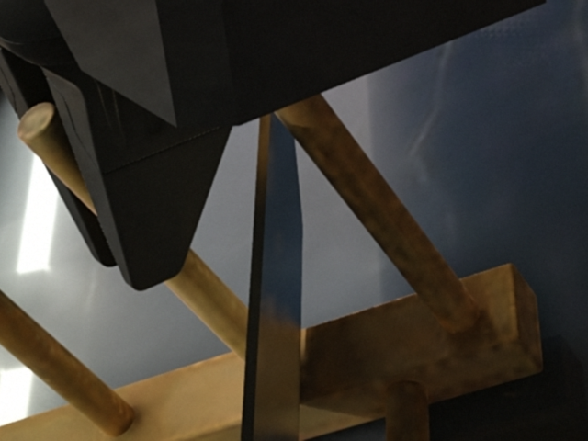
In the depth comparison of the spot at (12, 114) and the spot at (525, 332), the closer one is the spot at (525, 332).
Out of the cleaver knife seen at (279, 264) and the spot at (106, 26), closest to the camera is the spot at (106, 26).
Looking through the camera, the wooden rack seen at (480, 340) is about 31.3 cm away.
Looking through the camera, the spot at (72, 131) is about 27.0 cm away.
